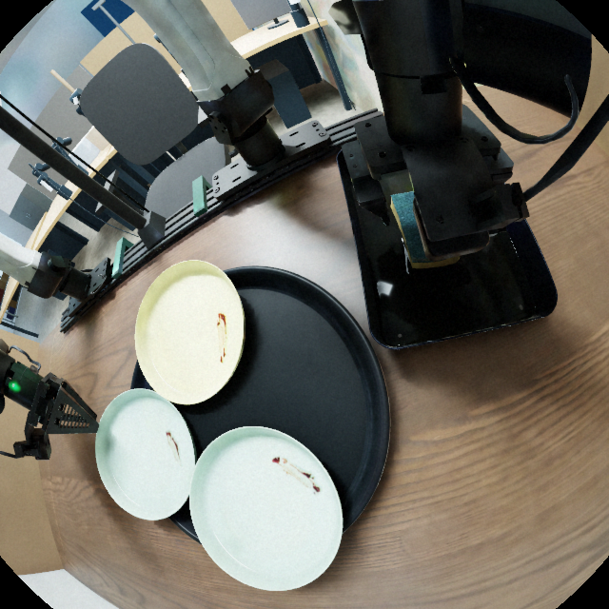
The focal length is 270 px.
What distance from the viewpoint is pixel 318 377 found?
0.891ft

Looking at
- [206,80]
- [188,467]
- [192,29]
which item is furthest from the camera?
[188,467]

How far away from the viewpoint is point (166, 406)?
0.32 meters

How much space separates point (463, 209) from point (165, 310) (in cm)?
37.1

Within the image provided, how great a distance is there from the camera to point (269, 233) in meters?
0.36

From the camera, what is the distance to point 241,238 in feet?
1.25

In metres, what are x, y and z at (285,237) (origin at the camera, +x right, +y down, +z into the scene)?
(-0.024, -0.089, 0.351)

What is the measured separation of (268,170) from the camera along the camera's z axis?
367mm

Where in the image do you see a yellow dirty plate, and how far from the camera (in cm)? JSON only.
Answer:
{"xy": [189, 319], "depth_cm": 33.8}

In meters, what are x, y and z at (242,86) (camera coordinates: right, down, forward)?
(-0.071, -0.247, 0.233)

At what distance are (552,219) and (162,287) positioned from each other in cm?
53.3

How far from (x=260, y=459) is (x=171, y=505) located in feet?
0.52

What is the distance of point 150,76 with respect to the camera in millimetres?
734

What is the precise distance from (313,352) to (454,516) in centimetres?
22.8

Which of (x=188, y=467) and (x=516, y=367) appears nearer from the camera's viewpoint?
(x=516, y=367)

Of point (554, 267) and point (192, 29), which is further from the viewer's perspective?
point (554, 267)

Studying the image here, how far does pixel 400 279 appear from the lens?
0.27 meters

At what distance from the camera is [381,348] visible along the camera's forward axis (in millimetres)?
261
